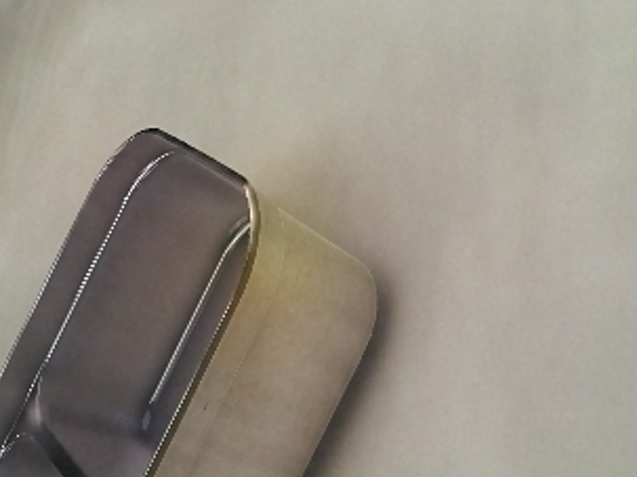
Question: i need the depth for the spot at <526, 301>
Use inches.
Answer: ~20.0 in

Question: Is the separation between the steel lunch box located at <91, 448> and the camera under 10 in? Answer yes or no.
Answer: No

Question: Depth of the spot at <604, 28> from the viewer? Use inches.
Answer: ~20.8 in

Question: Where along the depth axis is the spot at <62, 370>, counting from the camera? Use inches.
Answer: ~25.8 in

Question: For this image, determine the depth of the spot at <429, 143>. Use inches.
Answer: ~23.0 in

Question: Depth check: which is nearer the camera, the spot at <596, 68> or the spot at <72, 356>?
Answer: The spot at <596, 68>

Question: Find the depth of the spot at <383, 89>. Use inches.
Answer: ~24.5 in

